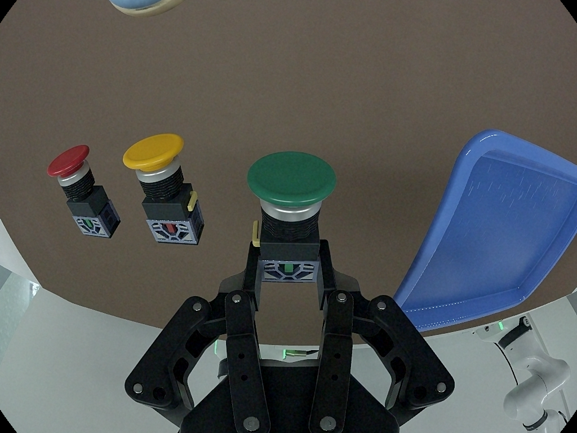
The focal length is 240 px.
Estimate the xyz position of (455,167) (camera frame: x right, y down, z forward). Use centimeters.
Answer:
(10.9, -3.2, 12.8)

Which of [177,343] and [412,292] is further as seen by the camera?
[412,292]

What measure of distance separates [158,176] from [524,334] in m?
0.918

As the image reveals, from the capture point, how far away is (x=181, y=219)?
0.149 metres

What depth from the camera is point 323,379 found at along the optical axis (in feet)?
0.234

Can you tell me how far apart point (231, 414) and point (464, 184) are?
0.594 feet

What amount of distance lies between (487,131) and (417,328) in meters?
0.254

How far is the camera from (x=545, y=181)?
0.150 meters

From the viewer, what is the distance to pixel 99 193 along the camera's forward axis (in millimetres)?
150

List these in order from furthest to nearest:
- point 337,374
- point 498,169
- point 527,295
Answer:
point 527,295 → point 498,169 → point 337,374

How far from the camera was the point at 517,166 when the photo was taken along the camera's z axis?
0.472 ft

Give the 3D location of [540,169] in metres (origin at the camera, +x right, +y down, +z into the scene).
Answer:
(0.254, -0.047, 0.141)

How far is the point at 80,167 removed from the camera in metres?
0.128

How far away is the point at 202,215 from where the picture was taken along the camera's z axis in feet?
0.580

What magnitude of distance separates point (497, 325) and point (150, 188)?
0.912m

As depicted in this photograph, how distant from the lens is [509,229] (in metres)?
0.189

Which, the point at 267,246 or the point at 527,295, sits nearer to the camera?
the point at 267,246
